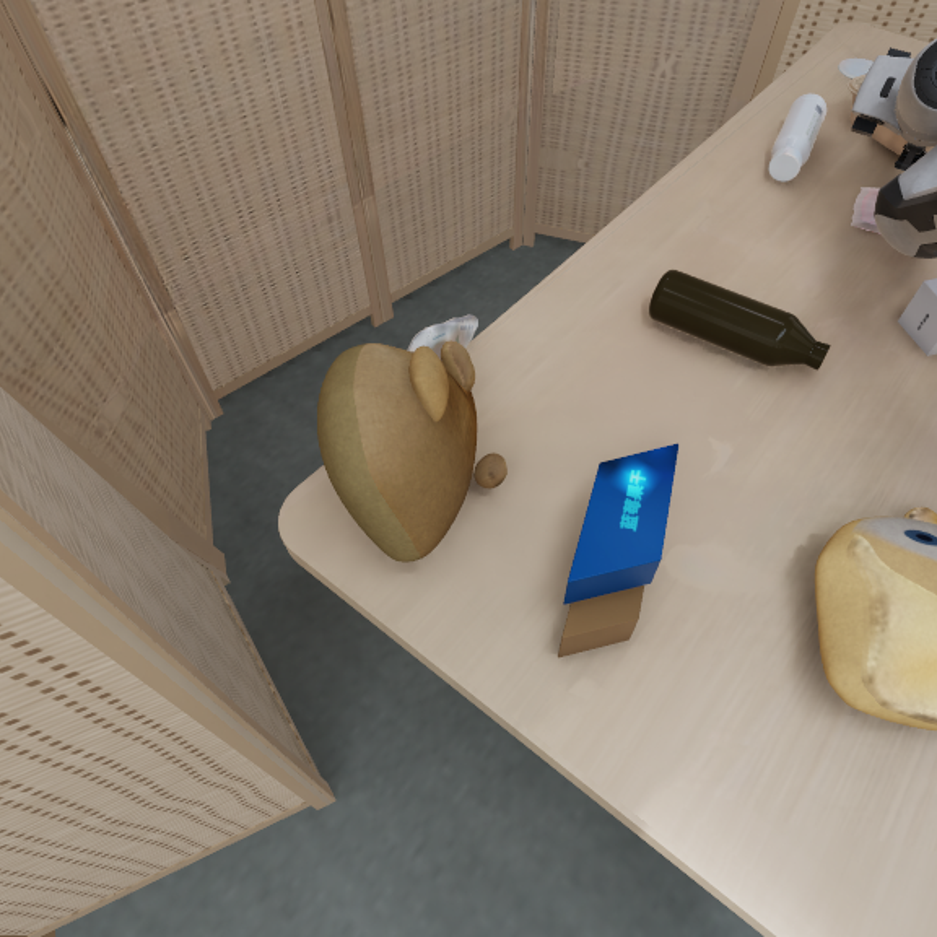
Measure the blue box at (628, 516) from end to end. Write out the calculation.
True size ≈ 12.9 cm
Opposite edges: (608, 593), (646, 450)
Size in pixels = √((646 − 608)² + (593 − 450)²) = 148 px
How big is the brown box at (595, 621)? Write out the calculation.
True size ≈ 6.7 cm
Opposite edges: (562, 630), (640, 611)
Size in pixels = √((640 − 562)² + (630 − 611)²) = 80 px
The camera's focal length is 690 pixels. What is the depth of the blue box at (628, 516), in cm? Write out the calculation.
Depth = focal length × true size ÷ size in pixels = 690 × 12.9 ÷ 148 = 60.1 cm
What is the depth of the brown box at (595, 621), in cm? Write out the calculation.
Depth = focal length × true size ÷ size in pixels = 690 × 6.7 ÷ 80 = 57.8 cm
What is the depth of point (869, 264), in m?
0.887
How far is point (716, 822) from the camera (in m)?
0.522
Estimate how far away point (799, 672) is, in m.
0.587
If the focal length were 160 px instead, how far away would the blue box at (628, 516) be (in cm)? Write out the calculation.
Depth = focal length × true size ÷ size in pixels = 160 × 12.9 ÷ 148 = 13.9 cm
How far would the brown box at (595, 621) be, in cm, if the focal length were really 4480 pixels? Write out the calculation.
Depth = focal length × true size ÷ size in pixels = 4480 × 6.7 ÷ 80 = 375.2 cm
